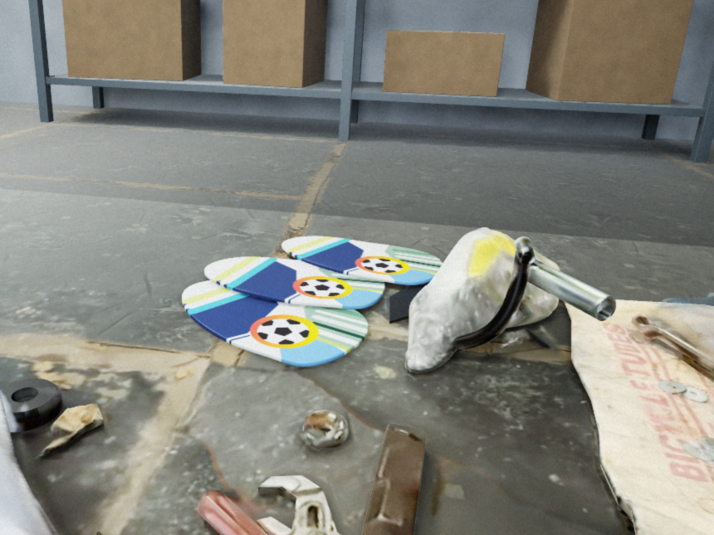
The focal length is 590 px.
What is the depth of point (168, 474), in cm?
50.4
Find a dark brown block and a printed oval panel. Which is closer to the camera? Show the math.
Dark brown block: pixel (392, 516), depth: about 44.0 cm
Printed oval panel: pixel (255, 274), depth: about 88.3 cm
Depths: 44.0 < 88.3
Closer: dark brown block
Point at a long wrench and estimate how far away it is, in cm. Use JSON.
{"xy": [638, 322], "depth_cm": 72.5}
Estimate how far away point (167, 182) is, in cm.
141.4
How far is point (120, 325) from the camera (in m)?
0.747
